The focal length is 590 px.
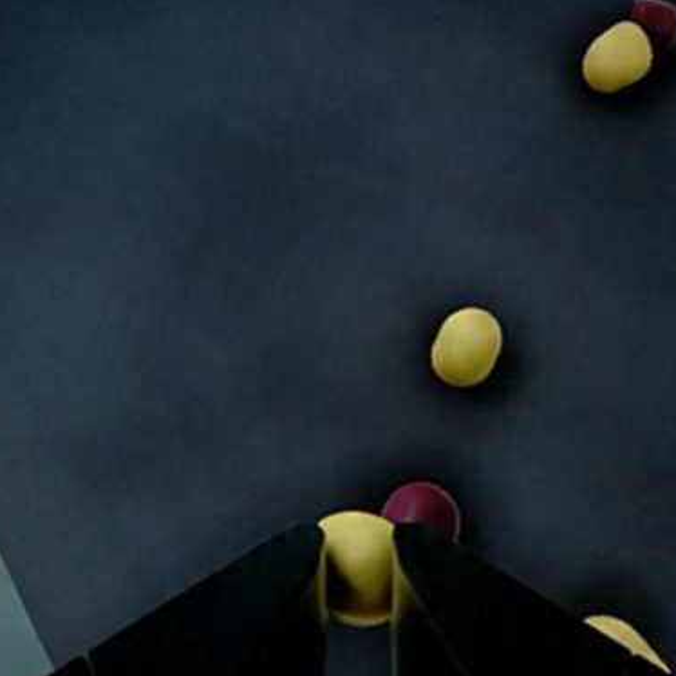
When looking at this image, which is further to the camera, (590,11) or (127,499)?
(590,11)

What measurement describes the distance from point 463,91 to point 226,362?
8.8 cm

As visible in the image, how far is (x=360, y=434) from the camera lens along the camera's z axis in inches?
4.24

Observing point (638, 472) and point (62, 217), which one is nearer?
point (638, 472)

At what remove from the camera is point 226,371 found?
0.114 m

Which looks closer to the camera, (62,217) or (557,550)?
(557,550)

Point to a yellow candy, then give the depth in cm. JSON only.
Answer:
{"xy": [358, 559], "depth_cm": 6.0}

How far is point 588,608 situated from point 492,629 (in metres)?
0.069

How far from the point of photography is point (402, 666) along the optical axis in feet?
0.170

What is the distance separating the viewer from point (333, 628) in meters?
0.094

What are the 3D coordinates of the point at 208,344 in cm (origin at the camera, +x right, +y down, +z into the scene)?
(-2.5, 0.1, 11.7)

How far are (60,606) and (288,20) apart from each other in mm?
143

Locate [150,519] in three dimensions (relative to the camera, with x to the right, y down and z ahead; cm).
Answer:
(-3.2, 3.2, 10.3)

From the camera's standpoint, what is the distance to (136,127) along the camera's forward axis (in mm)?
141

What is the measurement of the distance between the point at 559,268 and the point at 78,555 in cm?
10.6

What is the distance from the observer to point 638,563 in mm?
96

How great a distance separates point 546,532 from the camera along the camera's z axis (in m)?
0.099

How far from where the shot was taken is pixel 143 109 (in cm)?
14.3
